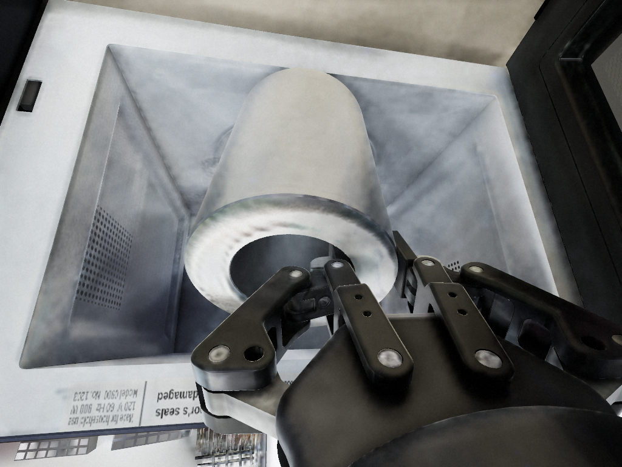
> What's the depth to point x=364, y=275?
approximately 14.9 centimetres
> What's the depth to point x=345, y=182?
approximately 12.9 centimetres
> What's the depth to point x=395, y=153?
approximately 34.0 centimetres
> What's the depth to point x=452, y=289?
approximately 10.5 centimetres
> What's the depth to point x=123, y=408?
approximately 13.6 centimetres
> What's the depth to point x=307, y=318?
approximately 12.7 centimetres
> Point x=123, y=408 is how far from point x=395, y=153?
approximately 32.2 centimetres
